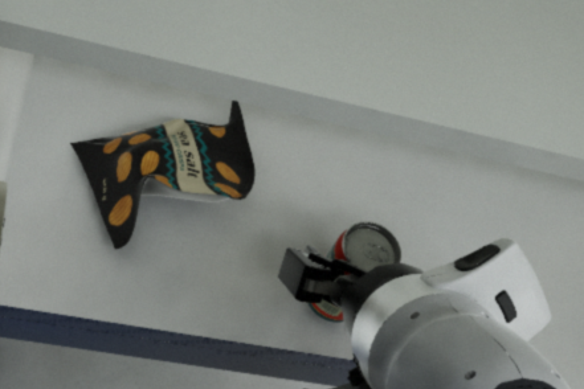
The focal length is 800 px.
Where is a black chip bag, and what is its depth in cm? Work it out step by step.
Pixel: (166, 171)
Opposite edges: (95, 195), (251, 154)
Span in the image = √((251 - 95)² + (195 - 154)²) = 161 px
Actual span ≈ 15.0 cm
Depth = focal length × actual span / span in the image = 800 × 15.0 / 161 = 74.5 cm
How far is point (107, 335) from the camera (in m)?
0.712
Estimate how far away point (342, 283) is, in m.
0.595
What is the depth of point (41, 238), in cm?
70.2
